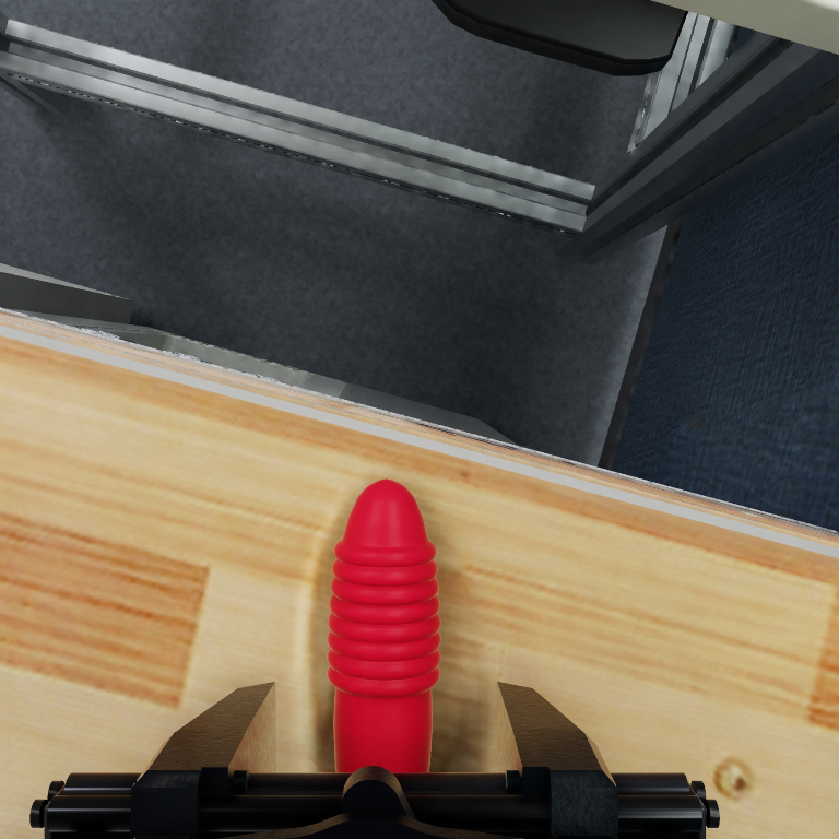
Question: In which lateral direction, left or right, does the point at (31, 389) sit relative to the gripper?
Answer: Left

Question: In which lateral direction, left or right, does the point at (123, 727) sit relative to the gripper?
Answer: Left

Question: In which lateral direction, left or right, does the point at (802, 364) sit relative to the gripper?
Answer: Right

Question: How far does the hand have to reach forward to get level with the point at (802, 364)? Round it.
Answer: 10in

